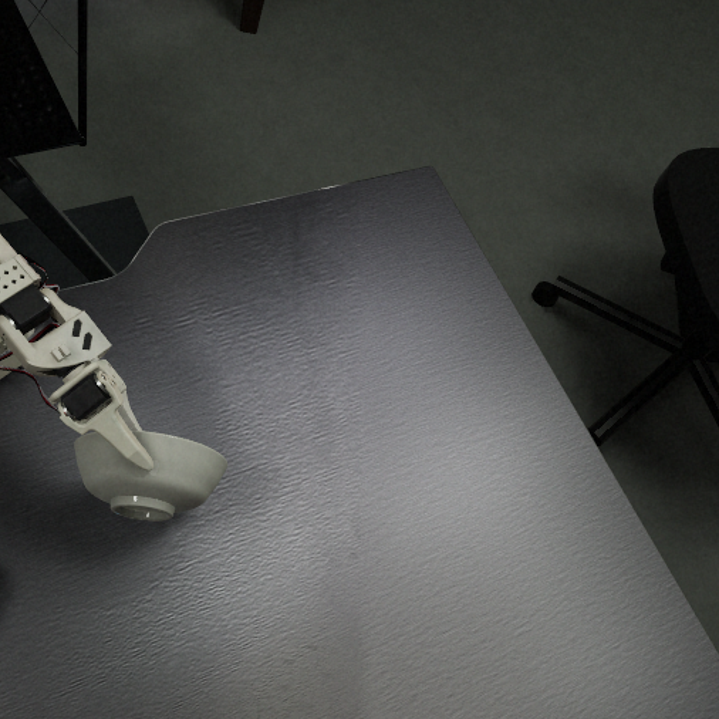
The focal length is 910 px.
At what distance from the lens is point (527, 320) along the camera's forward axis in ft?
6.627

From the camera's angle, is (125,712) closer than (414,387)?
Yes

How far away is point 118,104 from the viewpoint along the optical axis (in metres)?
2.037

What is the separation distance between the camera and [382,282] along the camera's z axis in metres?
1.079

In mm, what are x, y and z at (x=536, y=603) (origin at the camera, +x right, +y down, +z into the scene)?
(176, 242, 935)

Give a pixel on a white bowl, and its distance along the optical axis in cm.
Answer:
(195, 475), 77.9 cm

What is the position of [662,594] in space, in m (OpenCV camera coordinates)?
(0.314, 0.242, 0.973)

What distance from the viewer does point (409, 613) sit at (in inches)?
35.36

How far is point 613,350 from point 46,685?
1.527 m

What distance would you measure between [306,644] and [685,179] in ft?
3.851

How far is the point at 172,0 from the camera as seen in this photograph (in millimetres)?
2240

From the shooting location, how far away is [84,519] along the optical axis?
863 millimetres

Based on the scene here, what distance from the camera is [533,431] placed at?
3.379 feet

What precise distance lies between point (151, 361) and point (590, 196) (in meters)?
1.572

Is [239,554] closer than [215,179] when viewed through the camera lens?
Yes

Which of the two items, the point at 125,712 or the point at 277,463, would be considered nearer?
the point at 125,712

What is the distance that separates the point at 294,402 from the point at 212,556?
0.610 feet

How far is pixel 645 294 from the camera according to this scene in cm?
213.9
